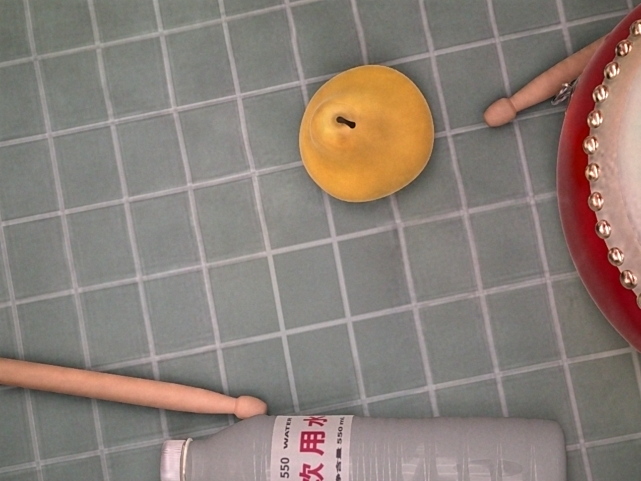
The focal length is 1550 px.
How far from the camera would you say the pear seen at 350,154 is (centimetres)? Answer: 84.5 cm.
Checking: how far is the wooden drumstick seen at 127,391 from my camera right now (centimetres)? Answer: 90.5 cm.
Please estimate how far the pear seen at 350,154 lies from the wooden drumstick seen at 127,391. Measure in centimetres. Answer: 19.6 cm.
Quick one: depth of the spot at pixel 507,158 (centimetres)? Answer: 91.1 cm.
